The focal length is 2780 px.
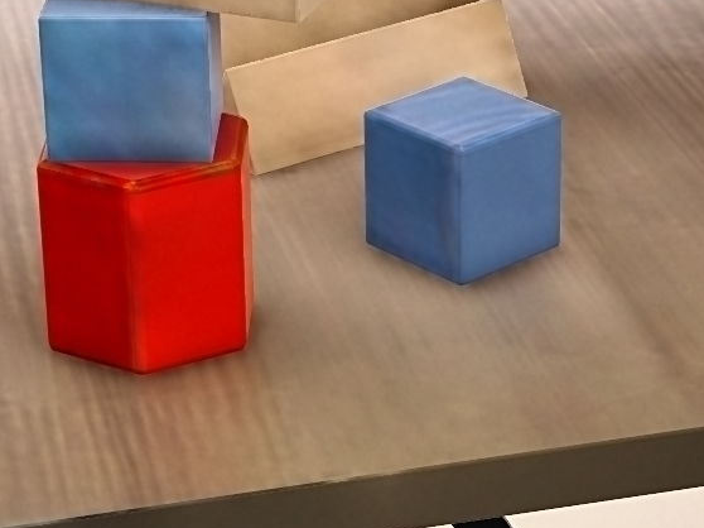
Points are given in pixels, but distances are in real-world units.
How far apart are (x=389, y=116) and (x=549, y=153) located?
0.109ft

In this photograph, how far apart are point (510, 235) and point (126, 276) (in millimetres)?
87

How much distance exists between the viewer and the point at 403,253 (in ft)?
1.86

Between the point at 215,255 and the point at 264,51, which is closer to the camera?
the point at 215,255

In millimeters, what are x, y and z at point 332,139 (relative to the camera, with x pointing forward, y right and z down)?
(617, -4, -28)

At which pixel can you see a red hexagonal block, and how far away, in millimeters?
[160, 235], 512 millimeters

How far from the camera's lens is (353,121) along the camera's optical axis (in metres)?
0.62

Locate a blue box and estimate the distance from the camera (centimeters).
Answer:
(464, 180), 54.6 centimeters

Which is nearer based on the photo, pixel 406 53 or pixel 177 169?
pixel 177 169

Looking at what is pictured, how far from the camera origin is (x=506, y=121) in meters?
0.56

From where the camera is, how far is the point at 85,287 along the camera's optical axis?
521 mm

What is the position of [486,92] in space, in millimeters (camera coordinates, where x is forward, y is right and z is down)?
(569, 27, -35)

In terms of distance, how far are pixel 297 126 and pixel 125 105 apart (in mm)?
107

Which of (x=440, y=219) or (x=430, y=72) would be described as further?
(x=430, y=72)

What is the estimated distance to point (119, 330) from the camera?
52.1cm

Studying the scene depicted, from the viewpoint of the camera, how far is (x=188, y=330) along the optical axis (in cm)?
52.3

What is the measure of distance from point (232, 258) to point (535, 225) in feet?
0.24

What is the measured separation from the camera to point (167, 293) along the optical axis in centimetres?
51.8

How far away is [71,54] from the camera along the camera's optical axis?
50.5cm
